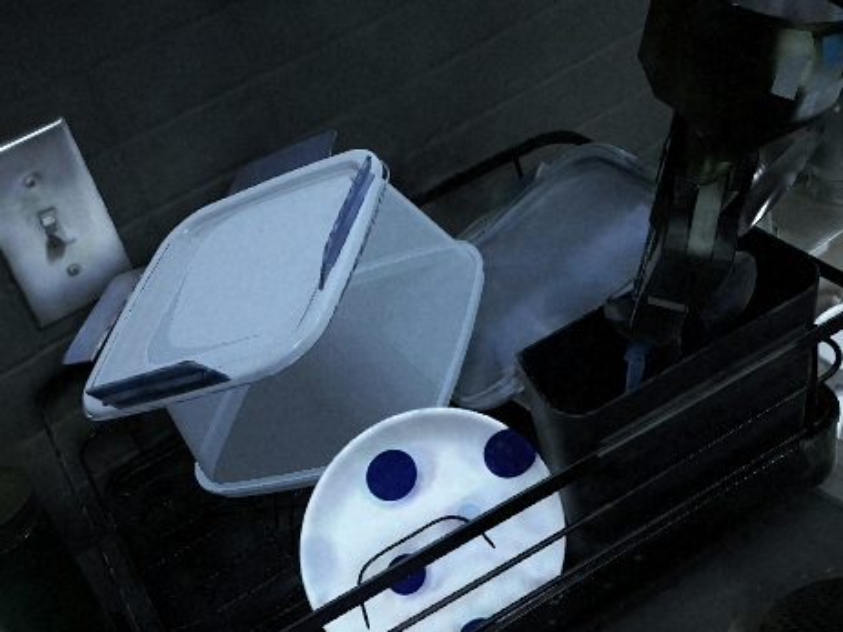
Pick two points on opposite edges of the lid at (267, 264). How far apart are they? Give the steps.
Physical size ≈ 20.7 cm
Edges: (91, 418), (384, 164)
Apparent size = √((384 - 91)² + (418 - 164)²) = 388 px
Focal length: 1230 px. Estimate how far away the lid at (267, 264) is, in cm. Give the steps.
Distance from the camera = focal length × physical size / apparent size = 1230 × 20.7 / 388 = 65.6 cm
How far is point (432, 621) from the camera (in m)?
0.627
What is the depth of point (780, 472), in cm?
65.7
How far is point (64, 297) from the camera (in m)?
0.742
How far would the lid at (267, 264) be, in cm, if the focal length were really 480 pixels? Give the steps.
Distance from the camera = focal length × physical size / apparent size = 480 × 20.7 / 388 = 25.6 cm
